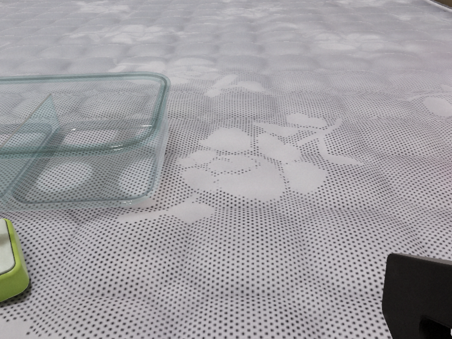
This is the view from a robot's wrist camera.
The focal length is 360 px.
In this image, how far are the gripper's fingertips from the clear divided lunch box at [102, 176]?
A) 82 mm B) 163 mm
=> B) 163 mm
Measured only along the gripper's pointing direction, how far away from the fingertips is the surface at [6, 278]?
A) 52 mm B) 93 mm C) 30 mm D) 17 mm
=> B) 93 mm
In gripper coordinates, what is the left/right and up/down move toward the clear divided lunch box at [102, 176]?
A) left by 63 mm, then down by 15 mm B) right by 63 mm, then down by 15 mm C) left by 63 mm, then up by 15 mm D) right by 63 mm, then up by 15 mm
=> A) left by 63 mm, then down by 15 mm
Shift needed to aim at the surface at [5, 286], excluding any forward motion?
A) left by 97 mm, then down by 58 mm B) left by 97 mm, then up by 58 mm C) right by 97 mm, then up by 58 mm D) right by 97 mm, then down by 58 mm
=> A) left by 97 mm, then down by 58 mm
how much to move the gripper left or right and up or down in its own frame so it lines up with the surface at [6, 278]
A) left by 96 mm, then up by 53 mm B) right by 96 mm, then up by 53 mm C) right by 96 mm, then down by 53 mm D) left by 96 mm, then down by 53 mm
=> D) left by 96 mm, then down by 53 mm
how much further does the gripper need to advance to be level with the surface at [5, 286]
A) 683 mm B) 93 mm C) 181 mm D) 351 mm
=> B) 93 mm
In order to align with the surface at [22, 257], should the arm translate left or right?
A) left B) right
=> A) left
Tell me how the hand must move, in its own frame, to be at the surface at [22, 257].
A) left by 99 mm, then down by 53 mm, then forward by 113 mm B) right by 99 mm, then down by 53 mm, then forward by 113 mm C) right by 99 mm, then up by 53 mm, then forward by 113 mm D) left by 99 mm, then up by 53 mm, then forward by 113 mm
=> A) left by 99 mm, then down by 53 mm, then forward by 113 mm
